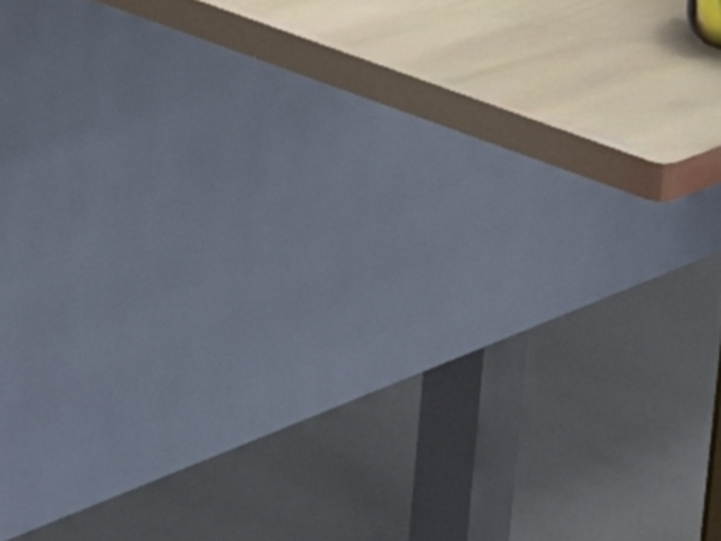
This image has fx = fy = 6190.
So how far is the surface at x=509, y=283 from the surface at x=355, y=351? Answer: They're about 0.13 meters apart.
Depth estimate for the surface at x=187, y=291, please. Answer: Roughly 3.04 meters.
Find the depth of the surface at x=338, y=540. Answer: I'd estimate 3.50 meters.
Distance of the surface at x=338, y=540 relative to the surface at x=242, y=240? Answer: Somewhere around 0.47 meters.
